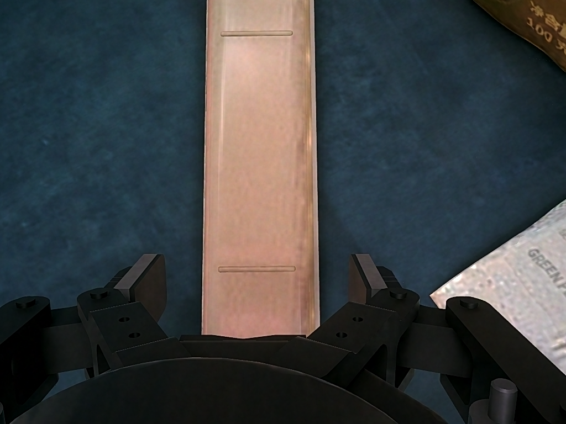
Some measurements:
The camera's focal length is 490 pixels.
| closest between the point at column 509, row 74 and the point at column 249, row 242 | point at column 249, row 242 |
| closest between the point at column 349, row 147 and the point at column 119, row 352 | point at column 119, row 352 |
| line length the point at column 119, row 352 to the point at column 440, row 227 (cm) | 16 |
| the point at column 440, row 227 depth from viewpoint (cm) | 22 |
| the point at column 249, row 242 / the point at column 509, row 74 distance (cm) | 14 |
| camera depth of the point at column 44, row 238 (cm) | 22 |
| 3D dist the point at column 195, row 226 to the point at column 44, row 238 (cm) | 7 |
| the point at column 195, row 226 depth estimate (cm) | 22 |
